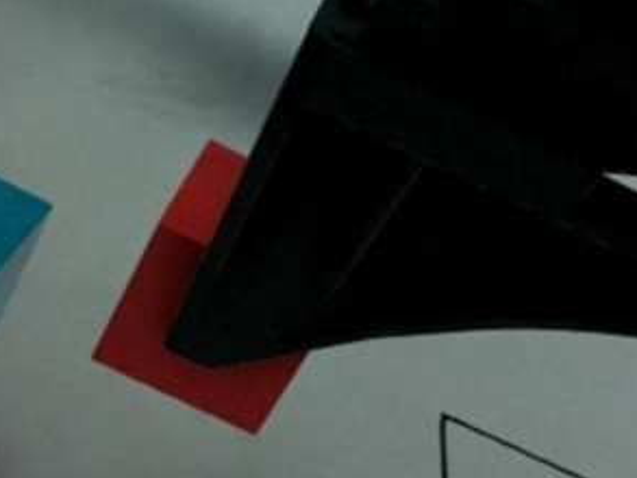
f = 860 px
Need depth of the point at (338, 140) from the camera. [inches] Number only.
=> 5.9
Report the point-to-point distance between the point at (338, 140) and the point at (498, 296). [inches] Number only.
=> 1.6
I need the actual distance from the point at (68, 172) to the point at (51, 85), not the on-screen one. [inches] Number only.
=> 2.6
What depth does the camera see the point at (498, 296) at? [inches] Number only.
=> 6.2
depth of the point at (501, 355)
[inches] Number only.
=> 16.7
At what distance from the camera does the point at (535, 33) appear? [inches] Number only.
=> 5.0
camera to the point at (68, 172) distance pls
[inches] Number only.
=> 14.5
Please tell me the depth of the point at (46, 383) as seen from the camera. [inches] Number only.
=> 11.2
